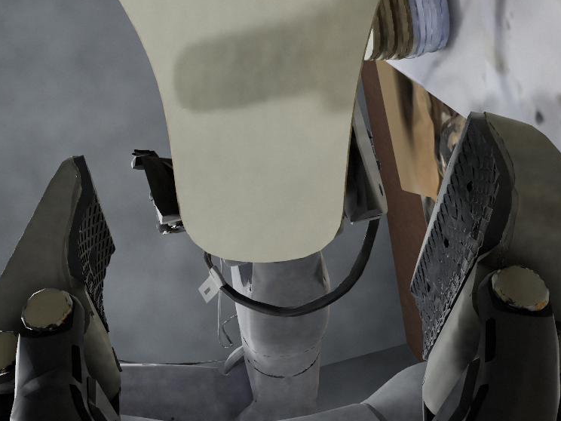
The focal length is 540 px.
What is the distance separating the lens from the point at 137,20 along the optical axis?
12.8cm

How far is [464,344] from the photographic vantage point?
9.2 centimetres

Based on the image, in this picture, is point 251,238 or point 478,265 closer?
point 478,265

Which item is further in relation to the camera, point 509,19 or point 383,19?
point 383,19

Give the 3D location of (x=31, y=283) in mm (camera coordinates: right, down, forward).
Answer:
(-46, 14, 97)

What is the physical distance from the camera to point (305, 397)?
58.1 centimetres

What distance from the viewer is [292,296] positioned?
43.0cm

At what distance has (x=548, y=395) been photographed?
0.235 ft

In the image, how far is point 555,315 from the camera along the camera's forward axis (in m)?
0.10

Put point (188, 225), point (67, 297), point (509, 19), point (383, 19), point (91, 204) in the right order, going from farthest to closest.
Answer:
point (383, 19), point (509, 19), point (188, 225), point (91, 204), point (67, 297)

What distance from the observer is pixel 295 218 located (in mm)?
186

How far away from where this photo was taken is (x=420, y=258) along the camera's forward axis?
13.4 cm

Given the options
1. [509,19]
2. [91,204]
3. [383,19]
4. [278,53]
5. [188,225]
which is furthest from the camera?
[383,19]

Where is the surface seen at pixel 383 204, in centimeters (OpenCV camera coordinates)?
(3.9, -0.2, 20.7)

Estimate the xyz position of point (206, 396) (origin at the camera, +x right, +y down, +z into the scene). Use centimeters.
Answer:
(-8.2, 20.5, 59.9)

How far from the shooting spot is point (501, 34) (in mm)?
304

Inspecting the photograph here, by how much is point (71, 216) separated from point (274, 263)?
295 millimetres

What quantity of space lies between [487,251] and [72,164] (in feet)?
0.28

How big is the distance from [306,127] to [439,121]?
191.6 centimetres

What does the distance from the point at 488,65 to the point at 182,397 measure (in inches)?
17.90

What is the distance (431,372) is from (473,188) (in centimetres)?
3.8

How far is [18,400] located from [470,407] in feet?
0.20

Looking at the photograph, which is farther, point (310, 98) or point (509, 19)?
point (509, 19)
